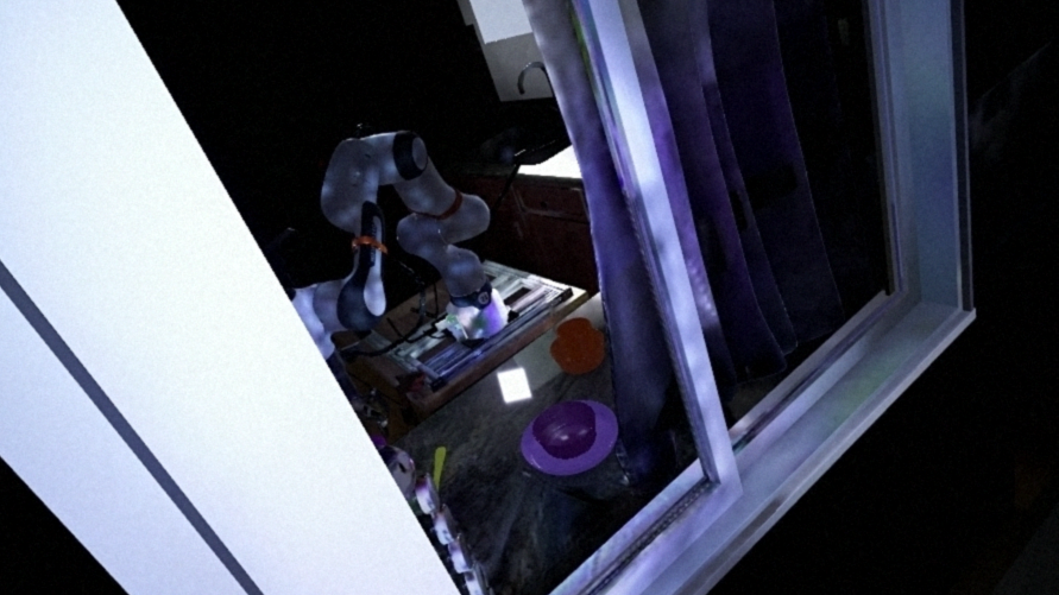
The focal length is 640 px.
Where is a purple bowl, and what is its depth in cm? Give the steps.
Location: (555, 435)
Opposite edges: (532, 430), (595, 430)
Size in pixels = 595 − 532 = 63 px
True size ≈ 12.0 cm
Depth = focal length × true size ÷ size in pixels = 640 × 12.0 ÷ 63 = 121.9 cm
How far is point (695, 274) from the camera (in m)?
0.909
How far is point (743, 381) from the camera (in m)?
1.121
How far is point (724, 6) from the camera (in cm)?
85.7
